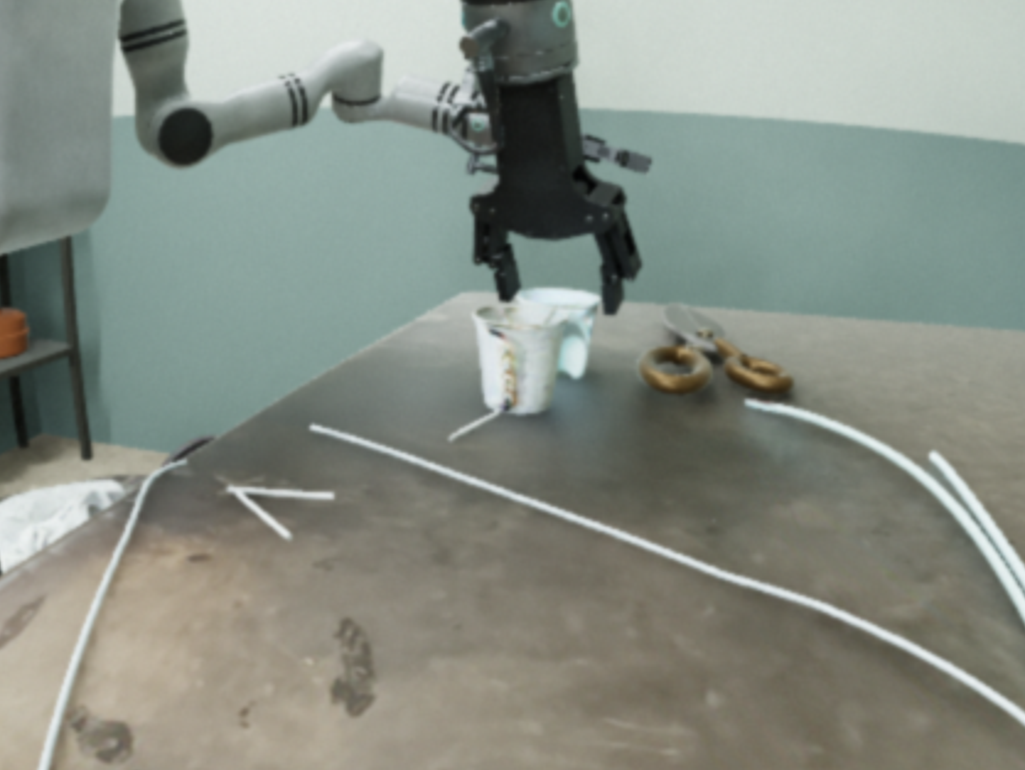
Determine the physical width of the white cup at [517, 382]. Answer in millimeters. 41 millimeters wide.
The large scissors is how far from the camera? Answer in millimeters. The camera is 464 millimeters from the large scissors.
